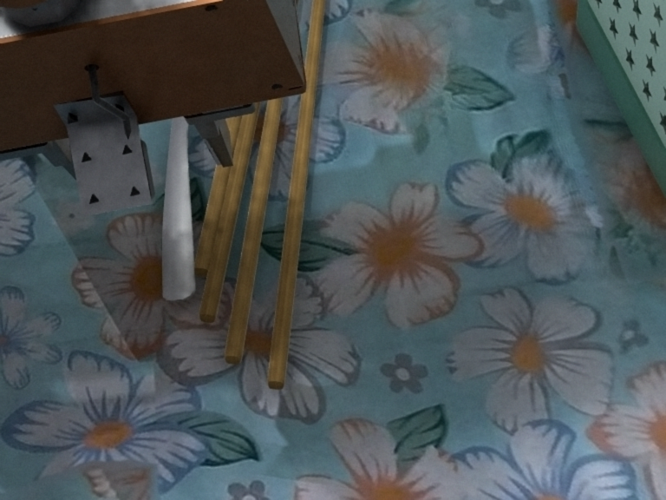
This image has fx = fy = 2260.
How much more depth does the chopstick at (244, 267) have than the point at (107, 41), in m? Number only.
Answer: 0.158
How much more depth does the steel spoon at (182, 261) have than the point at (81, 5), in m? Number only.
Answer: 0.169
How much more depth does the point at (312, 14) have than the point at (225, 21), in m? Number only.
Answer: 0.251
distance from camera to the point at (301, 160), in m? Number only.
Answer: 0.994
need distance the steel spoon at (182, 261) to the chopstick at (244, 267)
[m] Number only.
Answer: 0.027
